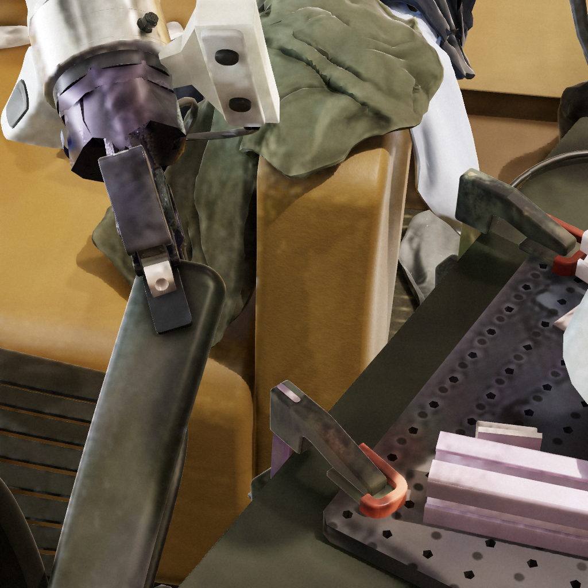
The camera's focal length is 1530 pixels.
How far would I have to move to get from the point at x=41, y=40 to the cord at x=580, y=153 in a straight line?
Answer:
My estimate is 15.9 in.
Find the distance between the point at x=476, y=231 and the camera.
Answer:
The point at x=476, y=231 sits about 41.9 in away.
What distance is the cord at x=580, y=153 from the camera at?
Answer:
43.9 in from the camera.
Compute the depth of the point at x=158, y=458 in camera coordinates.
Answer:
Its depth is about 34.2 in.
